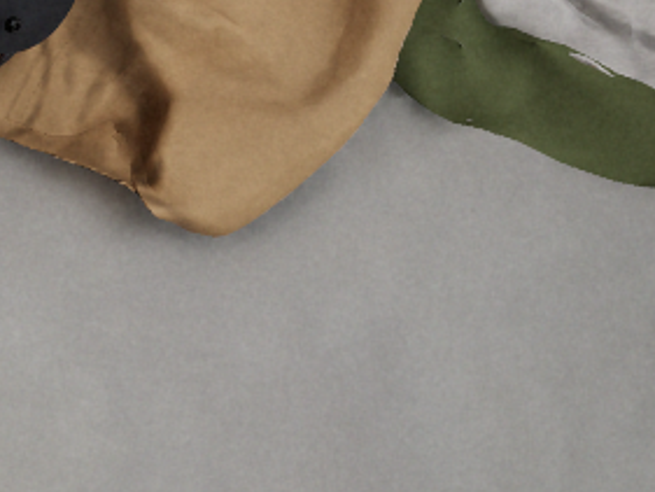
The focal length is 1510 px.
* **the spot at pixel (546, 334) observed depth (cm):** 59.1
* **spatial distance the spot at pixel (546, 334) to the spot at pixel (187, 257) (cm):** 14.1
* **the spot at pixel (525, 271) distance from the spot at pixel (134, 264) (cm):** 15.3
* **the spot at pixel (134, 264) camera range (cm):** 58.8
